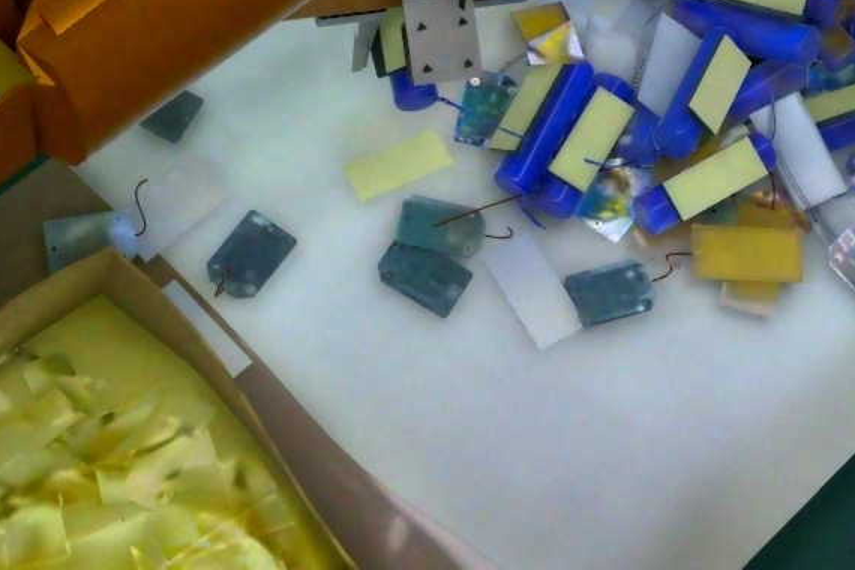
Prompt: width check, the dark blue-grey slab @ (237, 254) vs 0.04 metres: is it wider
Response: No

Prompt: I want to know how far the dark blue-grey slab @ (237, 254) is from the blue battery @ (426, 96). Round it.
Response: Roughly 0.10 metres

